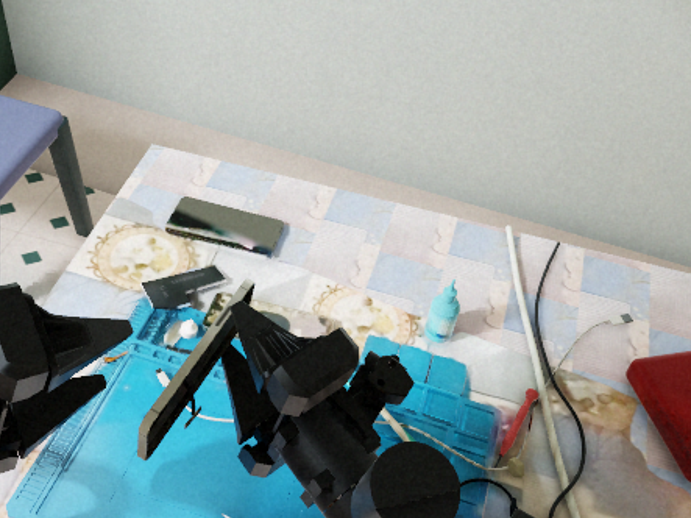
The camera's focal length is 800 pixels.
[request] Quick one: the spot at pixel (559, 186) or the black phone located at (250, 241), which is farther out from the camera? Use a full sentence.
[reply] Of the two, the black phone located at (250, 241) and the spot at pixel (559, 186), the farther is the spot at pixel (559, 186).
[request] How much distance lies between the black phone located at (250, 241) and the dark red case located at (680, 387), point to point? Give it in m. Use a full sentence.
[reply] The Euclidean distance from the black phone located at (250, 241) to the dark red case located at (680, 387) measures 0.54 m.
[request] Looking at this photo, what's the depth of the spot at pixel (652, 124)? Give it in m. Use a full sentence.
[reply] The depth of the spot at pixel (652, 124) is 2.03 m.
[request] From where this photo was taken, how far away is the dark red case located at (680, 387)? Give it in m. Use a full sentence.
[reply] In this image, the depth of the dark red case located at (680, 387) is roughly 0.93 m.
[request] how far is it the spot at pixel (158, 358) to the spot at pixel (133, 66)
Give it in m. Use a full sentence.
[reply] Measured in 3D, the distance from the spot at pixel (158, 358) to the spot at pixel (133, 66) is 1.65 m.
